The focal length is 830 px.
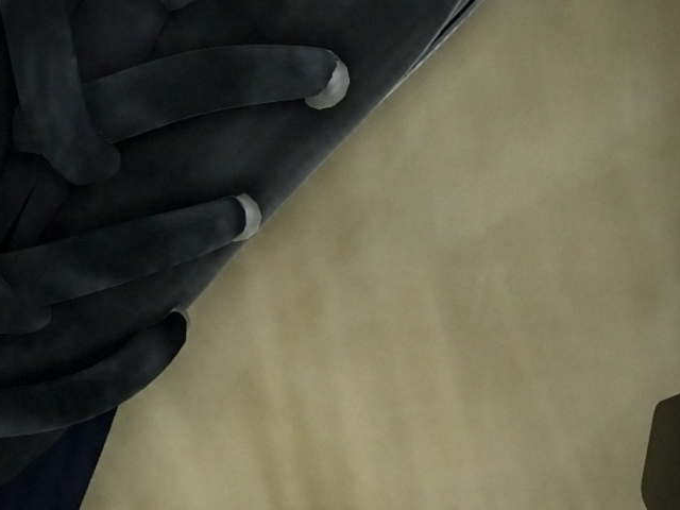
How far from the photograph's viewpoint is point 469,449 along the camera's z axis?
166mm

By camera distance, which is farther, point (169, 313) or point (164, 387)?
point (164, 387)

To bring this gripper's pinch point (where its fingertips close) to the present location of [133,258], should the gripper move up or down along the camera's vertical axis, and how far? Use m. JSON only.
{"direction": "up", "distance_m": 0.019}

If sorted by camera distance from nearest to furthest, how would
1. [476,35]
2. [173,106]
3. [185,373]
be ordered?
[173,106] < [476,35] < [185,373]

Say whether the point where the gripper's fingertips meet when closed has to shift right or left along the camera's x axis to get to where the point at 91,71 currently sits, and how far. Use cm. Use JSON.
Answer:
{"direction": "left", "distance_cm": 1.7}

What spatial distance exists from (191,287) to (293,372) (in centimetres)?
6.9

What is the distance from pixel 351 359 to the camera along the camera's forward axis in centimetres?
15.6

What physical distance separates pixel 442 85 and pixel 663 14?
0.121ft

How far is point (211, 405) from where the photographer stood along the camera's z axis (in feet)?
0.522

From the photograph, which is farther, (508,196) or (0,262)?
(508,196)

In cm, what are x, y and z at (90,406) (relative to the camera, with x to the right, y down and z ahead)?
(-2.4, 1.5, 8.2)

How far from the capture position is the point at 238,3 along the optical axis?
3.00 inches

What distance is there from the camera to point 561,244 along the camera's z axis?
149 mm

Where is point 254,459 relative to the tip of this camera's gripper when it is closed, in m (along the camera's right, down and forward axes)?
(-0.011, 0.021, 0.079)

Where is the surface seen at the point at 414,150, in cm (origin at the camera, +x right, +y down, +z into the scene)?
(1.3, -1.8, 14.0)

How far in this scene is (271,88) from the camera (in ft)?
0.254

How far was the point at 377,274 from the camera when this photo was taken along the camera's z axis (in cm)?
14.9

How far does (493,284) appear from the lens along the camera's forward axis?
0.151m

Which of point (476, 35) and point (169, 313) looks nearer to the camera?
point (169, 313)

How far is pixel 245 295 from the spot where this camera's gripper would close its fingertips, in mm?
66

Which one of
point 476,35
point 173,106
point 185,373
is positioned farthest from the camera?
point 185,373

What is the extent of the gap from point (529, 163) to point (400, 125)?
2.3 cm

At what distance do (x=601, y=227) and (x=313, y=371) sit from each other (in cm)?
5.9

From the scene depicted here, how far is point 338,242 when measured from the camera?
0.146 metres

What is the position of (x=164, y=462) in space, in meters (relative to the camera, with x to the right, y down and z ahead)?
(-0.035, 0.041, 0.164)

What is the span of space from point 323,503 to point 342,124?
0.101m

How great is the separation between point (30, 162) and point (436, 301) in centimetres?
9.0
